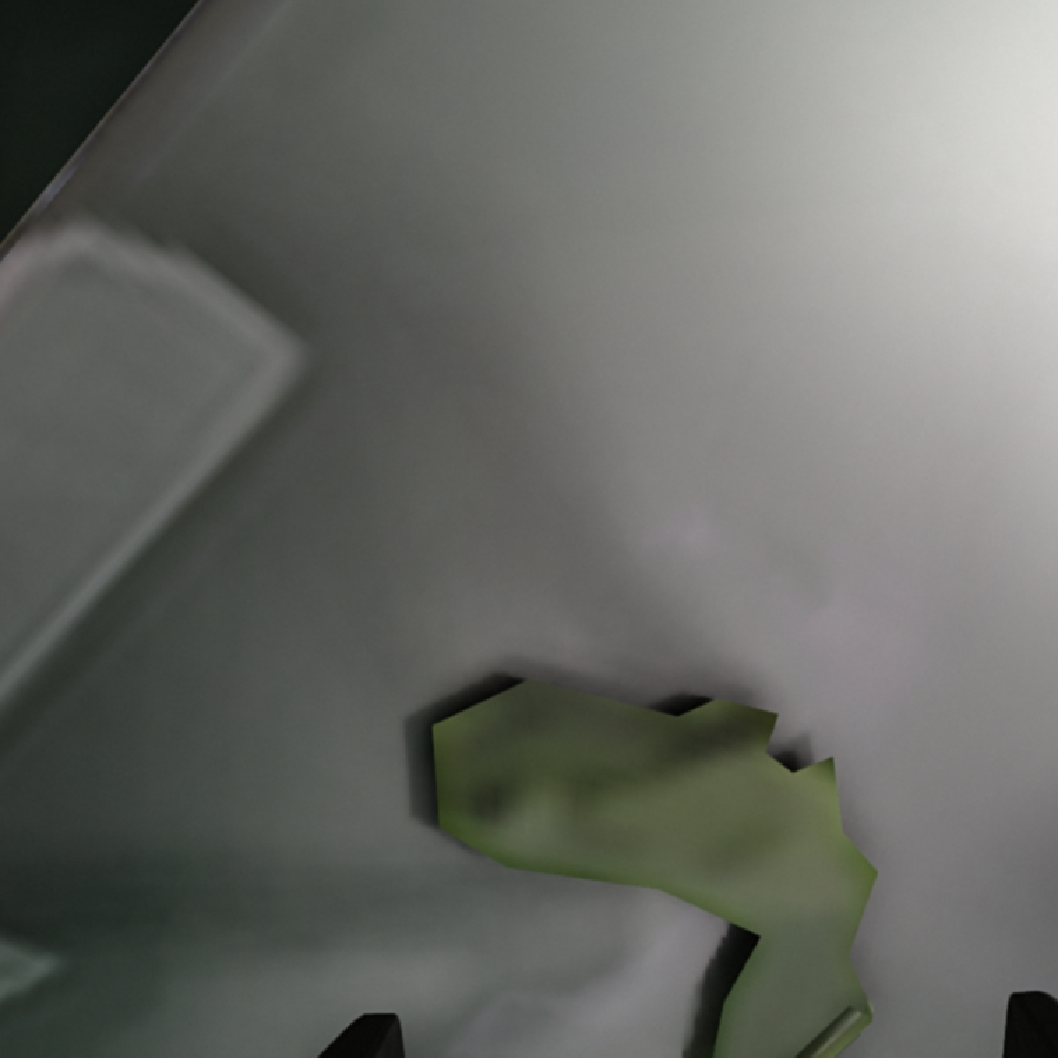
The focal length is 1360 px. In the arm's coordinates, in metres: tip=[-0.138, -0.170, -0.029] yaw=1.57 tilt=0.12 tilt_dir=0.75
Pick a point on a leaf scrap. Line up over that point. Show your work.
Leaf scrap: at (750, 866)
Going straight down, the gripper lands at: (676, 846)
Gap right in the picture ≈ 0.007 m
Gap up in the picture ≈ -0.003 m
Picture right, in the arm's axes = (cos(yaw), sin(yaw)) = (cos(1.57), sin(1.57)) = (0.001, 1.000)
Picture up, in the arm's axes = (-sin(yaw), cos(yaw)) = (-1.000, 0.001)
Move = gap right * picture right + gap up * picture up = 0.007 * (0.001, 1.000) + (-0.003) * (-1.000, 0.001) = (0.003, 0.007) m
Target = tip + move = (-0.138, -0.170) + (0.003, 0.007) = (-0.135, -0.163) m
Distance to move = sqrt(0.003^2 + 0.007^2) = 0.008 m
Lined up before moving (within 0.02 m)? 0.008 < 0.02, so yes
